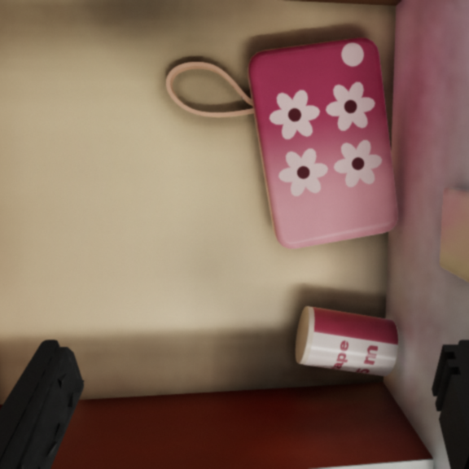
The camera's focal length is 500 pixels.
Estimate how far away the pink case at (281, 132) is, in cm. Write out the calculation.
True span ≈ 12.7 cm
Edges: (269, 49), (298, 248)
Apparent span = √((298 − 269)² + (248 − 49)²) = 201 px
Depth = focal length × true span ÷ apparent span = 500 × 12.7 ÷ 201 = 31.6 cm
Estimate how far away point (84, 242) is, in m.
0.342
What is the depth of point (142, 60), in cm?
32.8
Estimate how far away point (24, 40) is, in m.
0.317
